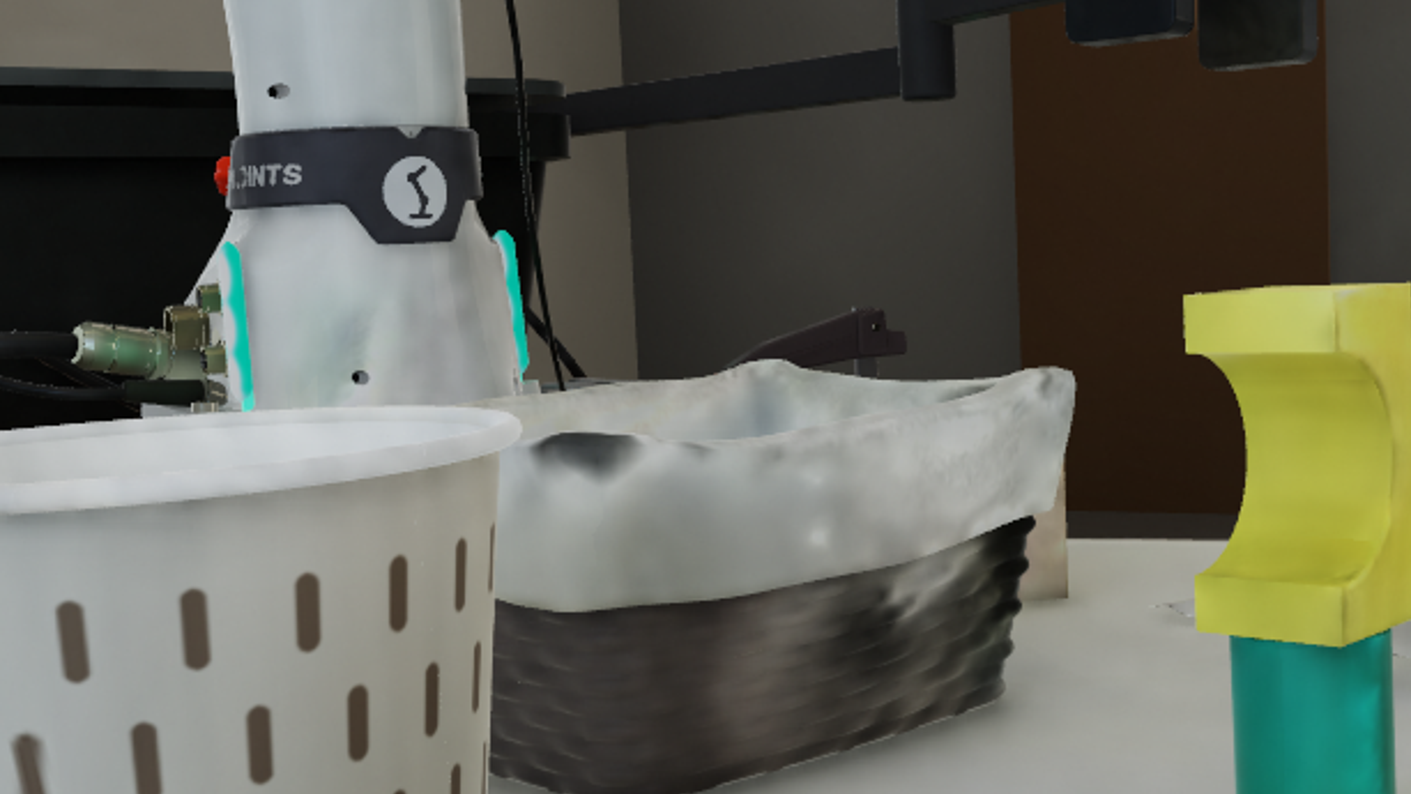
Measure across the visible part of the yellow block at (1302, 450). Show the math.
True span ~ 6.1 cm
Edge pixels: (1297, 285), (1308, 644)
Span in pixels = sqrt((1308 - 1297)**2 + (644 - 285)**2) = 359 px
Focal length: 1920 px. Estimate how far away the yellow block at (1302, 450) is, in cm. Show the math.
Distance from the camera = focal length * true span / span in pixels = 1920 * 6.1 / 359 = 32.6 cm
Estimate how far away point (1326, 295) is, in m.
0.321
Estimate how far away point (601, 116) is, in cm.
139.6
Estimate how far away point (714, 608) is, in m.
0.467
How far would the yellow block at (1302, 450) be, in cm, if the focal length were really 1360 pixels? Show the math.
Distance from the camera = focal length * true span / span in pixels = 1360 * 6.1 / 359 = 23.1 cm
